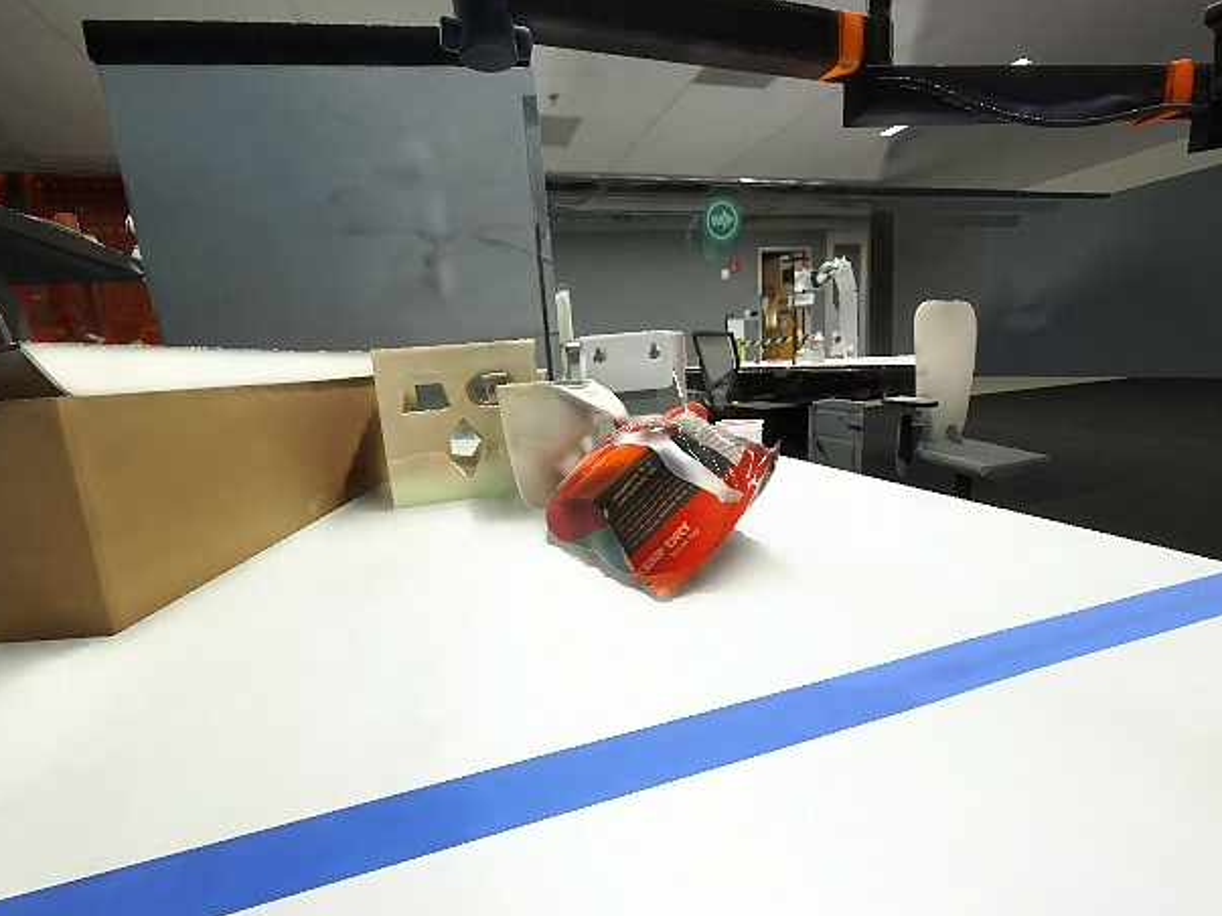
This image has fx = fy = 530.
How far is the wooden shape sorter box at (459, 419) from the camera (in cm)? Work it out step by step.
True span: about 14.2 cm
Opposite edges: (452, 344), (467, 500)
Span in pixels = sqrt((467 - 452)^2 + (500 - 344)^2) = 157 px
Depth = focal length * true span / span in pixels = 530 * 14.2 / 157 = 47.9 cm
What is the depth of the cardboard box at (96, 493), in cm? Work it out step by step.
True span: about 14.8 cm
Opposite edges: (87, 344), (106, 636)
Span in pixels = sqrt((106 - 87)^2 + (636 - 344)^2) = 293 px
Depth = focal length * true span / span in pixels = 530 * 14.8 / 293 = 26.8 cm
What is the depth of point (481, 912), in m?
0.118
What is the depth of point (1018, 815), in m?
0.131
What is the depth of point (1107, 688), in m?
0.174
